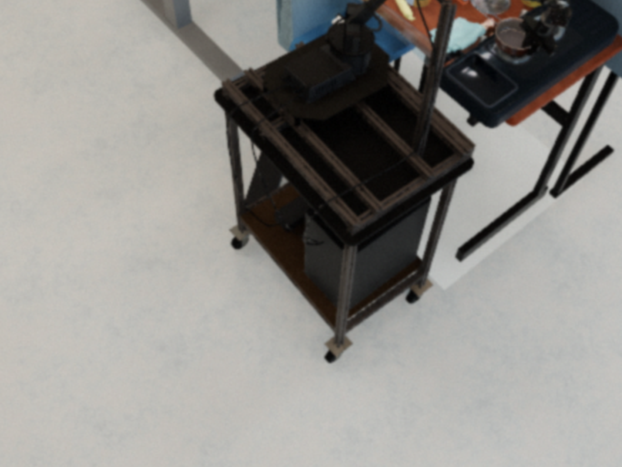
Is it more than 89 cm from the camera to the spot at (299, 210)? Return JSON.
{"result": true}

Determine whether the spot at (392, 158) is positioned farther from the camera than the spot at (326, 284). Return JSON.
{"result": false}

Where along the depth axis is the spot at (423, 141), counting from the camera (centimeters)? Return JSON.
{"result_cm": 161}

Is the spot at (527, 205) set back farther from the camera than the spot at (315, 302)? Return JSON.
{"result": true}

depth from camera for the spot at (572, 111)
Report lengths in centimeters. Return JSON.
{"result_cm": 201}

In the actual world, the spot at (326, 284) is how far from the spot at (315, 302) (centimeters)? Return JSON.
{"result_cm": 8}

What's the spatial distance between the spot at (572, 111) and the spot at (527, 205) (centimeters)? Return JSON.
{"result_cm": 40}

